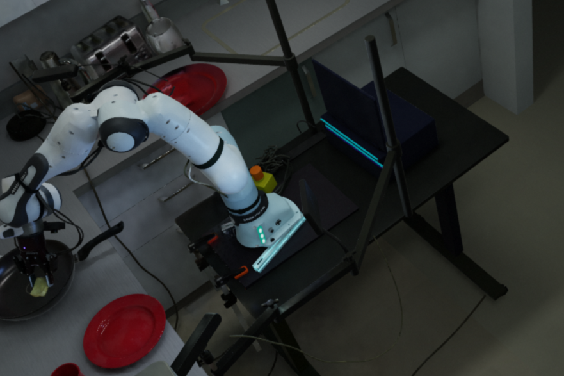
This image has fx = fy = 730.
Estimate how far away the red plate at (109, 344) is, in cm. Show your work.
Physical size ≈ 25.8 cm
Edges: (86, 356), (162, 306)
Size in the image = √((162 − 86)² + (356 − 306)²) = 91 px
Distance = focal length × physical size / size in the image = 730 × 25.8 / 91 = 207.0 cm
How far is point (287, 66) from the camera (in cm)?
245.9
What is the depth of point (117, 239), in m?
2.86
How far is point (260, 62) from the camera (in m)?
2.50
